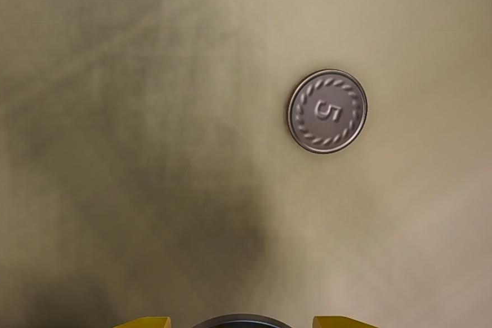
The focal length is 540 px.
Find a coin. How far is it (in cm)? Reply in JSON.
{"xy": [310, 116], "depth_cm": 14.8}
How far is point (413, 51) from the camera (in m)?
0.15
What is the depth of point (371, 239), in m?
0.17
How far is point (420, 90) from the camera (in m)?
0.16
